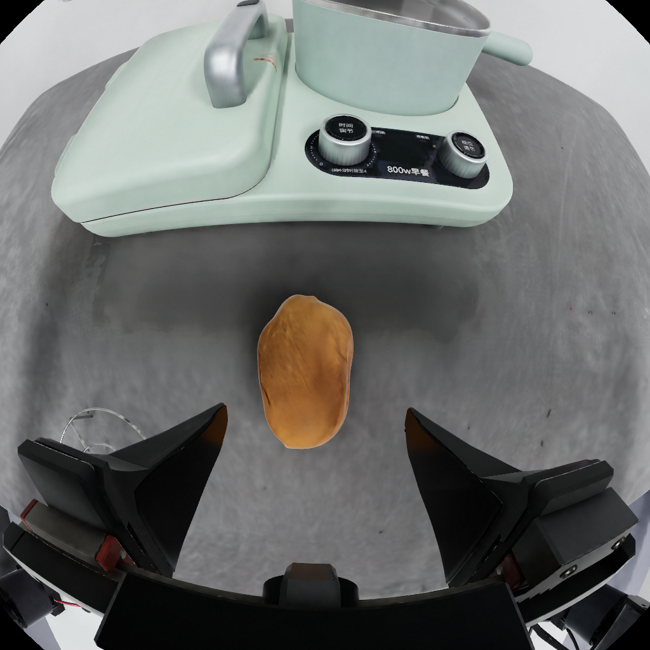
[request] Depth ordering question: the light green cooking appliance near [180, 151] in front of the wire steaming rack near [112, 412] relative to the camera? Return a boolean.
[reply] True
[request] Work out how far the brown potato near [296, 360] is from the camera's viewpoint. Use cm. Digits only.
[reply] 15.8
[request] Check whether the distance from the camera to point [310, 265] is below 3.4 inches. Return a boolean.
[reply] False
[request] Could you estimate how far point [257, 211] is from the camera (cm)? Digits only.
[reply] 17.5
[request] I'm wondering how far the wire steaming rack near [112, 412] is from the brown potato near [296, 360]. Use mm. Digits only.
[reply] 134
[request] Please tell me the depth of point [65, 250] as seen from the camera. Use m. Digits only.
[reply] 0.213
